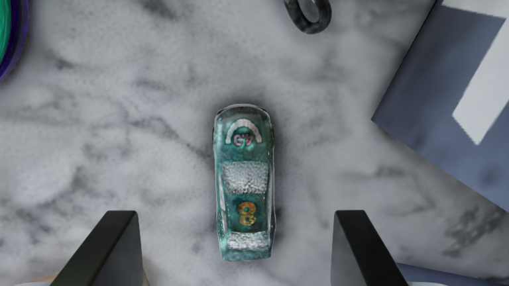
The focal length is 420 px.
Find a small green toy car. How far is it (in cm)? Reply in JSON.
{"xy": [238, 193], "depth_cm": 17.0}
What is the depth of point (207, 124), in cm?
18.1
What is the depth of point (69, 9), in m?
0.163
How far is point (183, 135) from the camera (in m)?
0.181
